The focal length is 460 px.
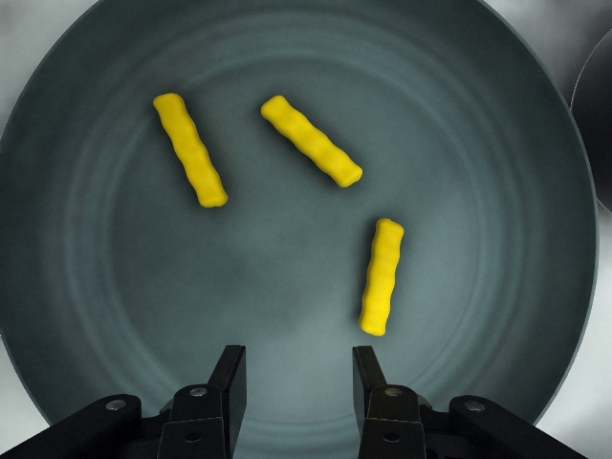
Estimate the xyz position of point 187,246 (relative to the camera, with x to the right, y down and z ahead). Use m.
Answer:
(-0.056, 0.008, 0.218)

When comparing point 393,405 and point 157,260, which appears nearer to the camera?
point 393,405

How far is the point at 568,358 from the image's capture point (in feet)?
0.618

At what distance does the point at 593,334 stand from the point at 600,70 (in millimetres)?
126

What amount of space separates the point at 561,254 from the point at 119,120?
207mm

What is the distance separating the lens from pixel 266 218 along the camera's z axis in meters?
0.216

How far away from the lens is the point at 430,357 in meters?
0.221

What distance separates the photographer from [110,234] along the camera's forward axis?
218 mm

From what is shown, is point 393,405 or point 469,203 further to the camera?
point 469,203

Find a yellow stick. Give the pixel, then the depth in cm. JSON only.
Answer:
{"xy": [389, 247], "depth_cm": 20.4}

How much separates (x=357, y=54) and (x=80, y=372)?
19.4 centimetres

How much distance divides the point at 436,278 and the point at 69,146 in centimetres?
18.0

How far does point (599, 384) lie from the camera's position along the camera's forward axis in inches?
8.98

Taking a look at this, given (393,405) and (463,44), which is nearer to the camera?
(393,405)

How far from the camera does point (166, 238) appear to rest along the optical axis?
0.218 meters

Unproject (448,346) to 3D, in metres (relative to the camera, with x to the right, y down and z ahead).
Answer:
(0.069, 0.057, 0.220)

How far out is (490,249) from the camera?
215 millimetres

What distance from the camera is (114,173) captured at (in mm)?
215
